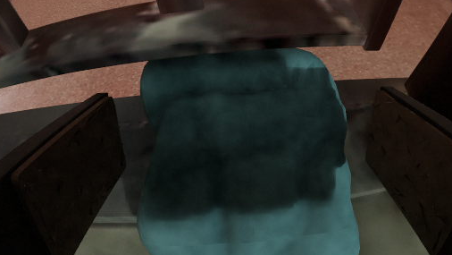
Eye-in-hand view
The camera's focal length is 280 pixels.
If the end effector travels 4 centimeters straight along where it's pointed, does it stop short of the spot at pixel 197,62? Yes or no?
no

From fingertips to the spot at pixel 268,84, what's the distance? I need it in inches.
My estimate: 0.8 inches.

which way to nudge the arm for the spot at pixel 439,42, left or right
Right!

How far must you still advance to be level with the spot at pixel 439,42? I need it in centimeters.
It's 2.6 centimeters.

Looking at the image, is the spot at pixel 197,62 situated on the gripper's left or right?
Easy: left.

